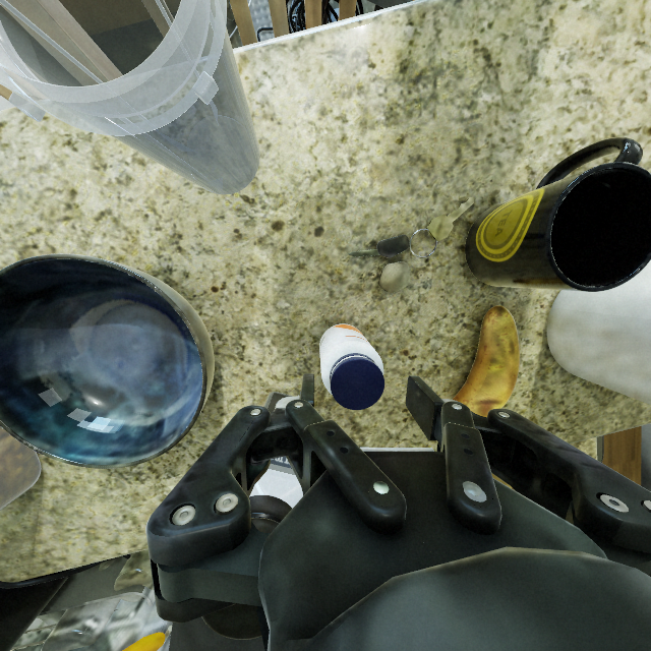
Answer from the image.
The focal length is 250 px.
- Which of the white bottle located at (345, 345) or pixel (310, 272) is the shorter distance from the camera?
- the white bottle located at (345, 345)
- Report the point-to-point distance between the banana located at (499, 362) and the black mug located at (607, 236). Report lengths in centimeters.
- 13.2cm
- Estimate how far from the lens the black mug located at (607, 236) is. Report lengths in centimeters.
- 20.4cm
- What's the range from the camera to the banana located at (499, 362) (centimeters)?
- 25.9cm
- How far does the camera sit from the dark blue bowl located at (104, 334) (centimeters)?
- 26.1cm
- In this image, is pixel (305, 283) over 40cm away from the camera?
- no
